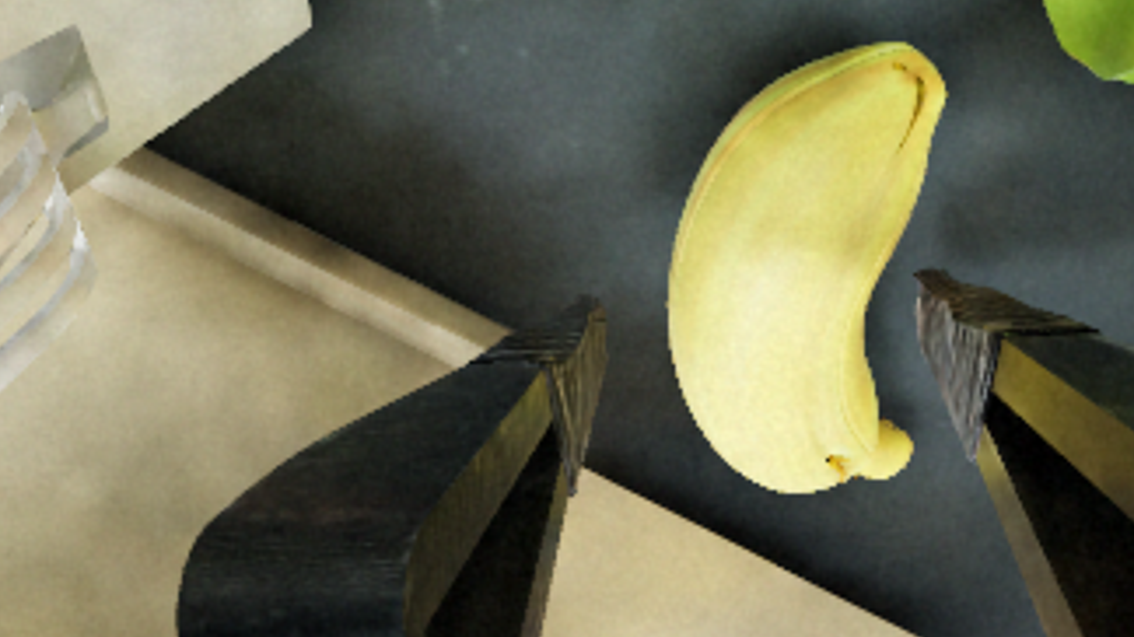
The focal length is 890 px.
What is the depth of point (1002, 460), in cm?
12.1
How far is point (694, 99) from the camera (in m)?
0.15
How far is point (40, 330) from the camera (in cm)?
8.8
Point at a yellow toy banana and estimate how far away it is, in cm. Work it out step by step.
Location: (761, 400)
Edges: (674, 252), (881, 270)
Apparent span = √((881 - 674)² + (270 - 252)²) = 208 px
Real span ≈ 3.2 cm
Distance = focal length · real span / apparent span = 890 · 3.2 / 208 = 13.7 cm
